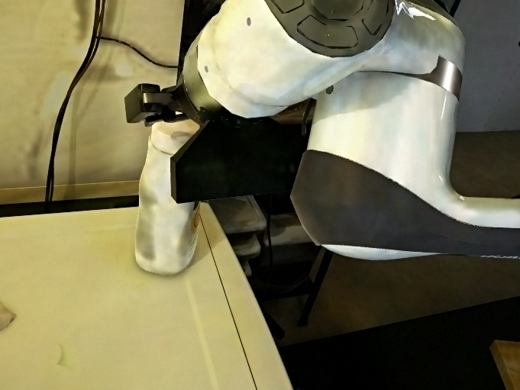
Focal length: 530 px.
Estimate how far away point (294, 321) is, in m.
1.953
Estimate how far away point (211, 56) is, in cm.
36.9
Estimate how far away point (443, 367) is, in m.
1.879
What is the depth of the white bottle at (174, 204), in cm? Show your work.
True span ≈ 8.5 cm
Edges: (139, 202), (199, 207)
Span in pixels = √((199 - 139)² + (207 - 202)²) = 60 px
Depth = focal length · true span / span in pixels = 530 · 8.5 / 60 = 75.1 cm
